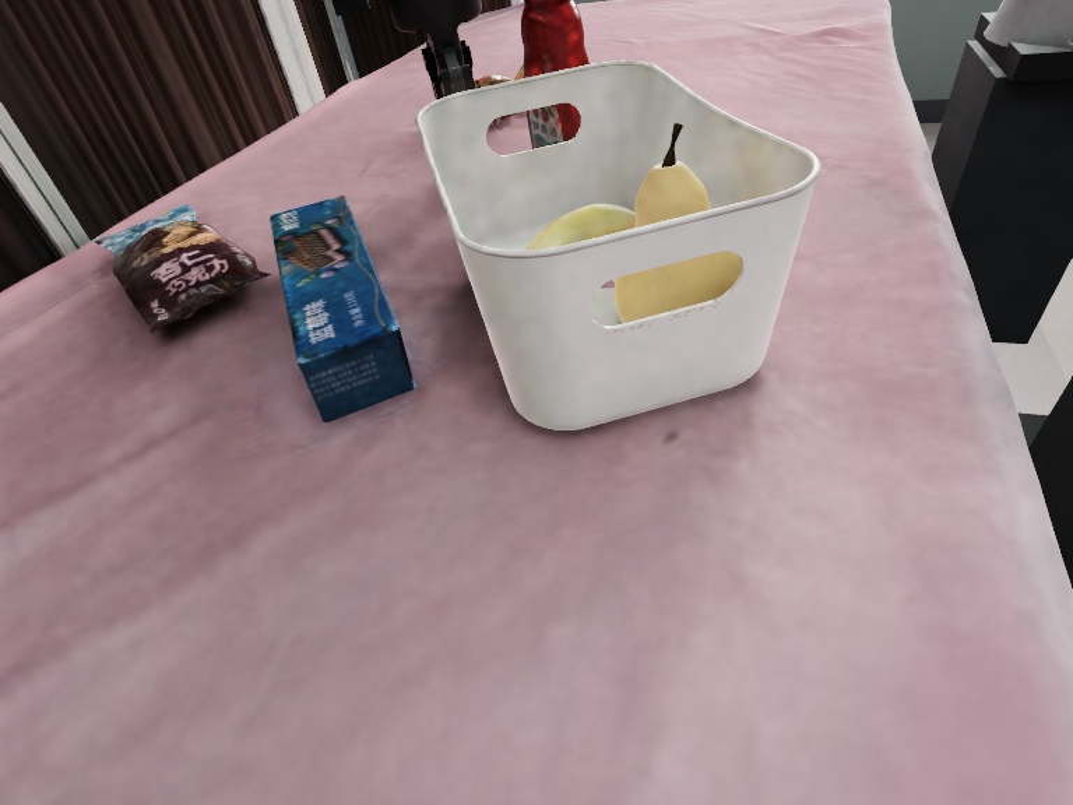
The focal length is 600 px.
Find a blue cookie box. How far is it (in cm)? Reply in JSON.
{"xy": [351, 355], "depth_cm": 32.4}
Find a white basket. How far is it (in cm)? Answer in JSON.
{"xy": [548, 351], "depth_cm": 26.7}
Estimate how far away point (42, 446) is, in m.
0.363
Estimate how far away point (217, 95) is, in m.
0.810
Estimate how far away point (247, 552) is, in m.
0.281
